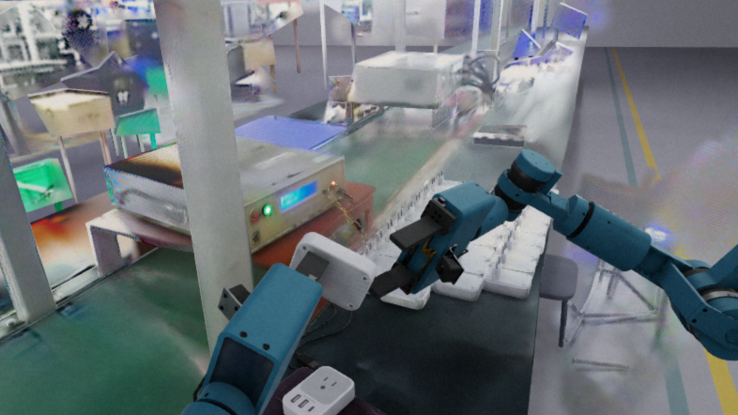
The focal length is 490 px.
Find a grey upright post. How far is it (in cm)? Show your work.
Location: (199, 70)
Edges: (159, 41), (224, 30)
Apparent size = sqrt((224 - 159)^2 + (41 - 30)^2) = 66 px
True size ≈ 7.1 cm
Depth = focal length * true size / apparent size = 490 * 7.1 / 66 = 52.7 cm
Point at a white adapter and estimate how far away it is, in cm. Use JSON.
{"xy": [312, 412], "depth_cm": 58.6}
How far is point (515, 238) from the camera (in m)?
1.07
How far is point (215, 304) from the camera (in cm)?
64.6
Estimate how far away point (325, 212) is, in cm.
96.7
